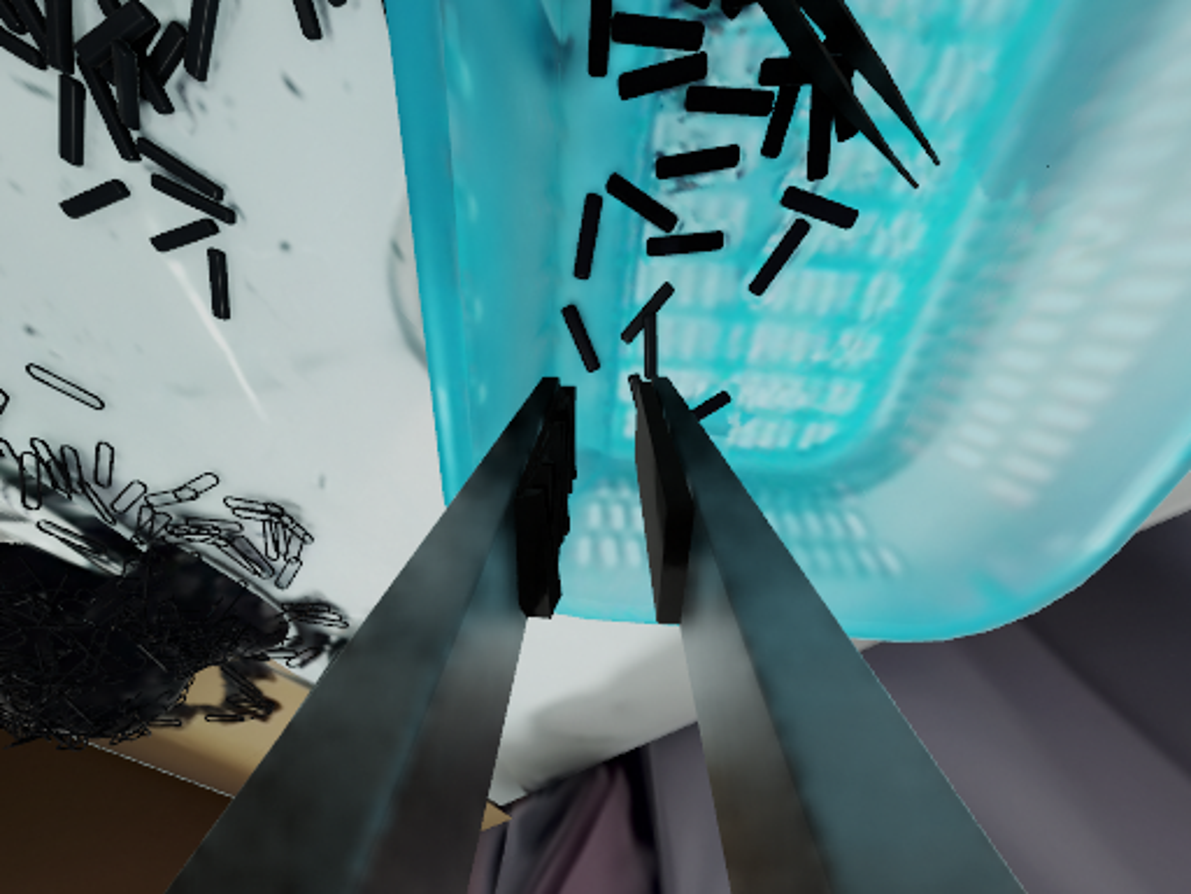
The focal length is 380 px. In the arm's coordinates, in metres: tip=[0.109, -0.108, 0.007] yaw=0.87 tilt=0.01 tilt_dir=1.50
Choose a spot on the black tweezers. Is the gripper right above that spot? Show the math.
Black tweezers: pixel (833, 82)
Spot straight below the gripper: (605, 351)
Gap right in the image: about 0.061 m
Gap up in the image: about 0.075 m
Image right, in the arm's axes = (cos(yaw), sin(yaw)) = (cos(0.87), sin(0.87)) = (0.645, 0.764)
Image up, in the arm's axes = (-sin(yaw), cos(yaw)) = (-0.764, 0.645)
Move = gap right * image right + gap up * image up = 0.061 * (0.645, 0.764) + 0.075 * (-0.764, 0.645) = (-0.018, 0.095) m
Goal = tip + move = (0.109, -0.108) + (-0.018, 0.095) = (0.091, -0.013) m
Distance to move = sqrt((-0.018)^2 + 0.095^2) = 0.097 m
Lined up (within 0.02 m)? 0.097 >= 0.02, so no
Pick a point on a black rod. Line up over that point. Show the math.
Black rod: pixel (219, 266)
Spot straight below the gripper: (605, 351)
Gap right in the image: about -0.143 m
Gap up in the image: about 0.033 m
Image right, in the arm's axes = (cos(yaw), sin(yaw)) = (cos(0.87), sin(0.87)) = (0.645, 0.764)
Image up, in the arm's axes = (-sin(yaw), cos(yaw)) = (-0.764, 0.645)
Move = gap right * image right + gap up * image up = -0.143 * (0.645, 0.764) + 0.033 * (-0.764, 0.645) = (-0.117, -0.088) m
Goal = tip + move = (0.109, -0.108) + (-0.117, -0.088) = (-0.008, -0.196) m
Distance to move = sqrt((-0.117)^2 + (-0.088)^2) = 0.146 m
Lined up already (within 0.02 m)? 0.146 >= 0.02, so no
